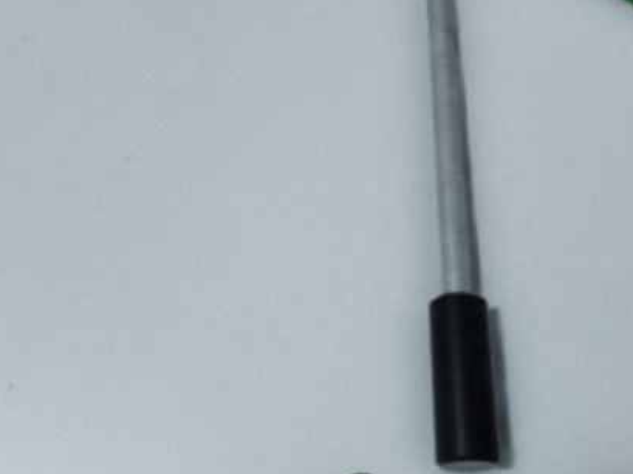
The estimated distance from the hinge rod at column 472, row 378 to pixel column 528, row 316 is 25mm.
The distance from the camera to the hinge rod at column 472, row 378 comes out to 141mm.
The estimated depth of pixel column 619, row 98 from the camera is 180mm.
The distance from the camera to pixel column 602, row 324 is 156mm.
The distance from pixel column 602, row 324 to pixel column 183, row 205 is 95mm.
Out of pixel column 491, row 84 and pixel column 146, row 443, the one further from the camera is pixel column 491, row 84.
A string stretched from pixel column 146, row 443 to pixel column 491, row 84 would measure 113mm.
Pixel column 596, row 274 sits 161mm from the camera.
